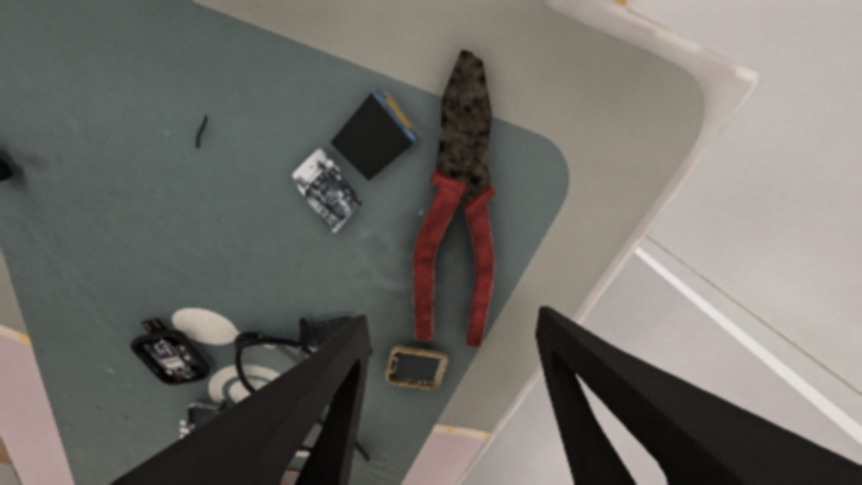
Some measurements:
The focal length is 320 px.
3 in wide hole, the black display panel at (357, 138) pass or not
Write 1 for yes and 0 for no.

1

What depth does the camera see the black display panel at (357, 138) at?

About 6.4 in.

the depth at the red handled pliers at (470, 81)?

Estimated at 5.7 in.

